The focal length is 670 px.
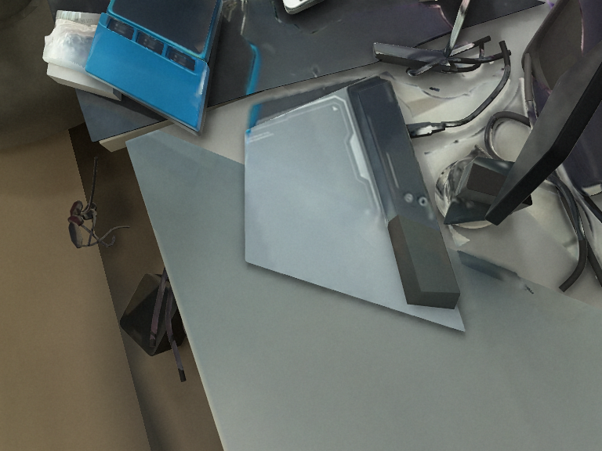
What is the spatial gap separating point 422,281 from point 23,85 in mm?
909

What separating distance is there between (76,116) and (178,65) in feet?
2.550

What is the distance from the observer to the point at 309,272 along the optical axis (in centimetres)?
67.8

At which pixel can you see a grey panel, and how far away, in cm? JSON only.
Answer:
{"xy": [378, 216], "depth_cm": 68.0}

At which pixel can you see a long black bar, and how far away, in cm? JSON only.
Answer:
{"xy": [556, 125], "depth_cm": 51.0}

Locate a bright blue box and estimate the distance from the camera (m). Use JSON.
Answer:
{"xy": [143, 59], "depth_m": 0.664}

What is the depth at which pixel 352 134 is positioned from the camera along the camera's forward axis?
27.21 inches

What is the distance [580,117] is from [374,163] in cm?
23.5

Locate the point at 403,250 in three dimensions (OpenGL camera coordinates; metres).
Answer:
(0.102, -0.025, -0.663)

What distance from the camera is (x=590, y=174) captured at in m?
0.644

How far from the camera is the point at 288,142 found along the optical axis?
695 millimetres

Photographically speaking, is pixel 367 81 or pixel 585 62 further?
pixel 367 81

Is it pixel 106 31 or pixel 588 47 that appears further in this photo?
pixel 106 31

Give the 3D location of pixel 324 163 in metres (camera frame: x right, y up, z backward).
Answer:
(0.024, 0.064, -0.690)

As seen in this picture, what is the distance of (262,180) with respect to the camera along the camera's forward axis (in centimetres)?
69.2

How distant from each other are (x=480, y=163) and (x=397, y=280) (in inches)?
5.86

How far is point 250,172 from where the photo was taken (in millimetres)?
694

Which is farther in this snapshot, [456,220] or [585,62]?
[456,220]

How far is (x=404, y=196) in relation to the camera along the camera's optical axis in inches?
26.12

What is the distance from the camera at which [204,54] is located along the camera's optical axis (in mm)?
660
